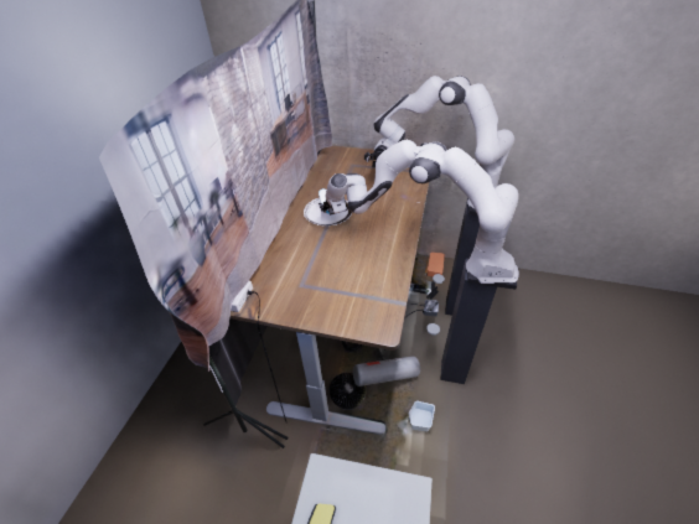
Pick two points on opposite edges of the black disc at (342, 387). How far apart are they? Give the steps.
True span ≈ 21.2 cm
Endpoints: (333, 378), (360, 404)
Span in pixels = √((360 − 333)² + (404 − 378)²) = 37 px
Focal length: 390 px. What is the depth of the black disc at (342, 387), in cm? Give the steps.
Distance from the camera = focal length × true span ÷ span in pixels = 390 × 21.2 ÷ 37 = 223.5 cm
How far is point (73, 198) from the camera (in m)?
1.653
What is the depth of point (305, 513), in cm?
158.3
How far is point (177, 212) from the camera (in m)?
1.158
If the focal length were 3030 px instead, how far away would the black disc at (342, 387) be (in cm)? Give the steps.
Distance from the camera = focal length × true span ÷ span in pixels = 3030 × 21.2 ÷ 37 = 1736.1 cm
